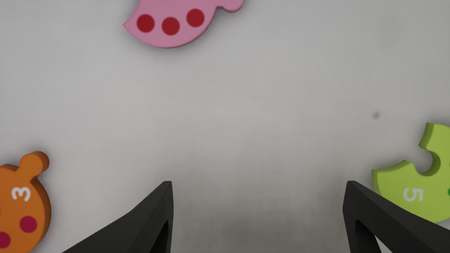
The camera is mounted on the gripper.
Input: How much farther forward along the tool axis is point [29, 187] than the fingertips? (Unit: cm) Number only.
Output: 3.9
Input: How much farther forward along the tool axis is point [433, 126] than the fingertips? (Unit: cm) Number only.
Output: 5.1
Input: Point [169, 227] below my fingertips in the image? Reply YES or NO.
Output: YES
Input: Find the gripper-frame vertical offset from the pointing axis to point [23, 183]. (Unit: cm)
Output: 2.6 down
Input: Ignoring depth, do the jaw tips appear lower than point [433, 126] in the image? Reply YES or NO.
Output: YES
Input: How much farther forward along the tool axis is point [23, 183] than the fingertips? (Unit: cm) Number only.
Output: 4.0
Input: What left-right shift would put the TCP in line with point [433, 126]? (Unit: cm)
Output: 8.7 to the right
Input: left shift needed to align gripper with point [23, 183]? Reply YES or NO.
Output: YES
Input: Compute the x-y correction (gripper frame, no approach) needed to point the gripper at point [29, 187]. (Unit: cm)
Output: 10.7 to the left / 2.7 down
